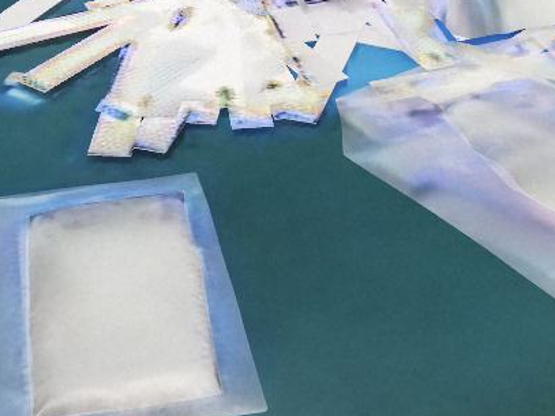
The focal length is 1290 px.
Operator: what is the distance from camera to the point at 122,146 minus the distance to the point at 177,295
Tell me briefly.
Robot: The gap is 2.4in.
Operator: How far does the white packet located at 66,302 lie from the point of view of this shot? Tell me briefly.
Robot: Around 13.9in.
Operator: So how far away from us is the translucent bag located at 491,173 in this picture? Tell me briefly.
Robot: 16.0in, roughly.
Operator: Tell me the distance from the viewpoint to the point at 321,104. Tell me briefly.
Robot: 17.3in, roughly.
Operator: What's the depth to the point at 209,83? Tell me briefly.
Robot: 17.6in, roughly.
Operator: Check whether the distance from the camera to the point at 52,36 exceeds 10in.
Robot: Yes
